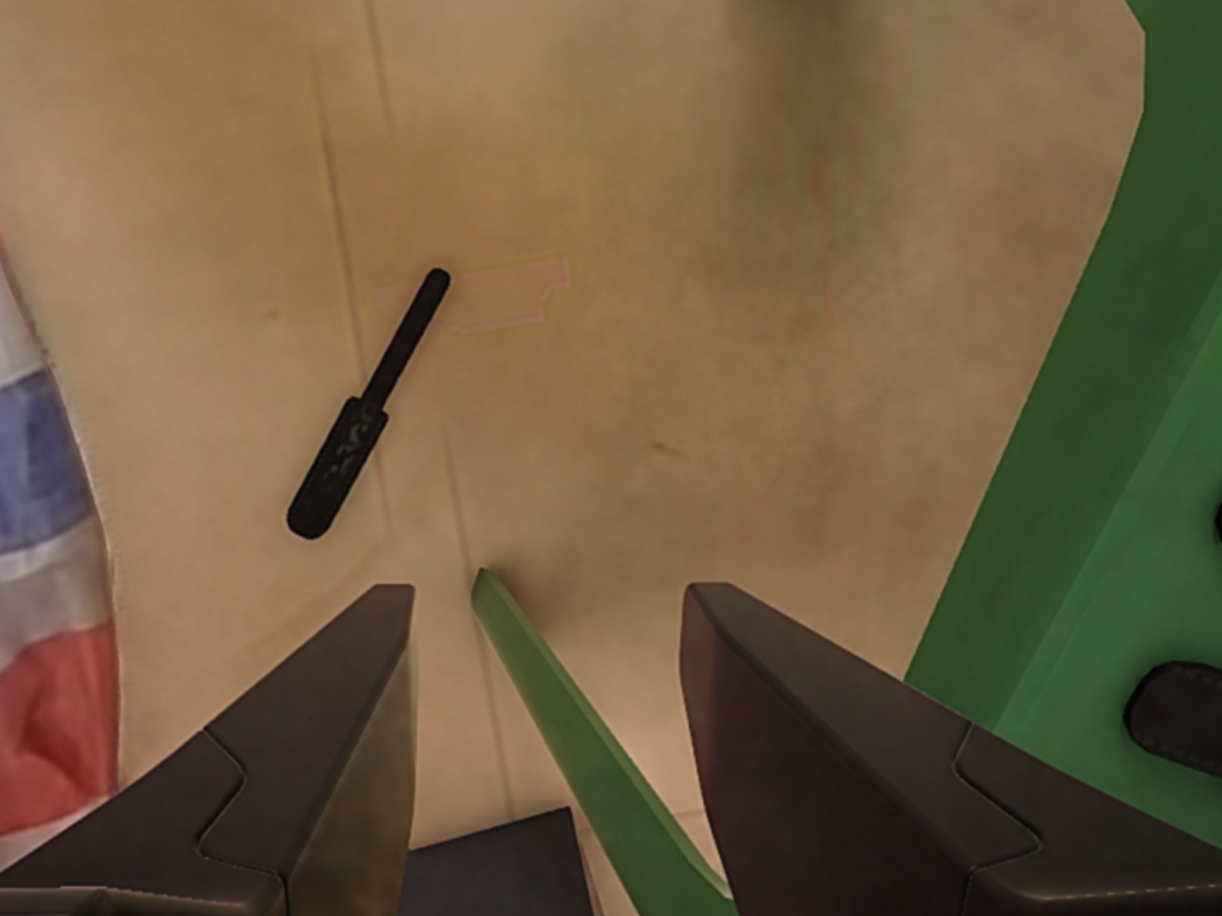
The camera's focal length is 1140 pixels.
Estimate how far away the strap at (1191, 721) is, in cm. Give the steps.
True span ≈ 1.9 cm
Endpoints: (1176, 762), (1212, 665)
Span in pixels = √((1212 − 1176)² + (762 − 665)²) = 103 px
Distance = focal length × true span ÷ span in pixels = 1140 × 1.9 ÷ 103 = 21.0 cm
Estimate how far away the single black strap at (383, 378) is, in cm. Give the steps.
True span ≈ 12.7 cm
Endpoints: (299, 536), (443, 269)
Span in pixels = √((443 − 299)² + (536 − 269)²) = 303 px
Distance = focal length × true span ÷ span in pixels = 1140 × 12.7 ÷ 303 = 47.8 cm
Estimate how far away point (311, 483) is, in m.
0.474
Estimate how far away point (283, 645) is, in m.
0.498
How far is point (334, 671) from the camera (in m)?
0.086
